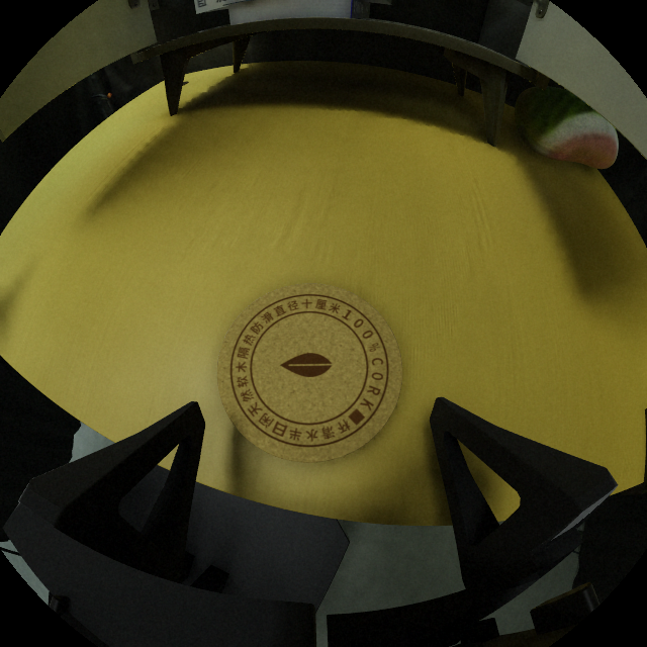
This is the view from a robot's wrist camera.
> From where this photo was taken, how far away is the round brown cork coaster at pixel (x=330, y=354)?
14.1 cm
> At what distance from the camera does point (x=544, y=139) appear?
24.5 cm
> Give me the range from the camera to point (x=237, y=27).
16.9 cm
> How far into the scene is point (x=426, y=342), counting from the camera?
15.2 cm
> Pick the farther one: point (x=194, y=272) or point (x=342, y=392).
point (x=194, y=272)
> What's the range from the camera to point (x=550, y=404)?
13.3 cm
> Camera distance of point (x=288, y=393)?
13.2 cm
